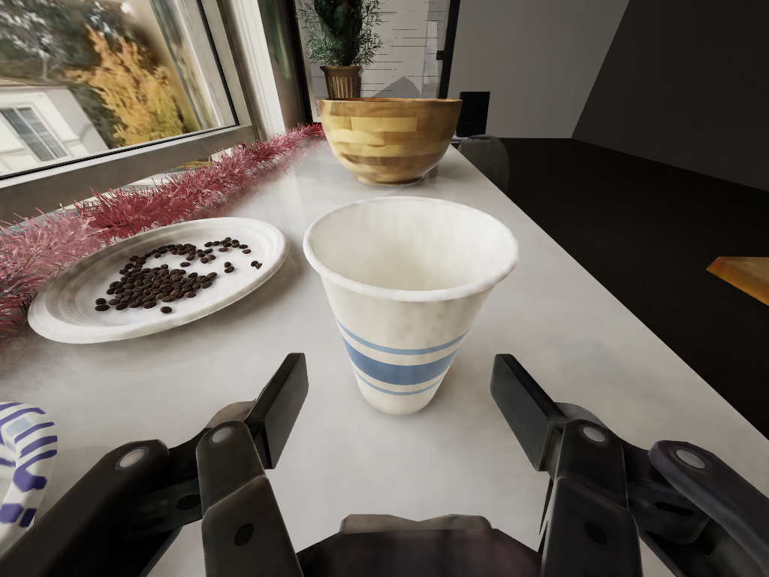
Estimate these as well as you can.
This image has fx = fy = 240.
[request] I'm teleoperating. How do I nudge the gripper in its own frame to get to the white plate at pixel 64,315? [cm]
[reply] Go 27.4 centimetres to the left, 1.3 centimetres down and 7.7 centimetres forward.
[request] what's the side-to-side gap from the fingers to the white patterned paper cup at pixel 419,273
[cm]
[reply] 1.7 centimetres to the right, approximately.
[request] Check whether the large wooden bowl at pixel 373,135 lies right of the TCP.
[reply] No.
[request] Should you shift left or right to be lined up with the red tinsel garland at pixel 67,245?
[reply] From what I can see, left.
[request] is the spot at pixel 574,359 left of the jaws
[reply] No.
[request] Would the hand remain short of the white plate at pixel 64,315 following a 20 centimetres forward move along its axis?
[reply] No.
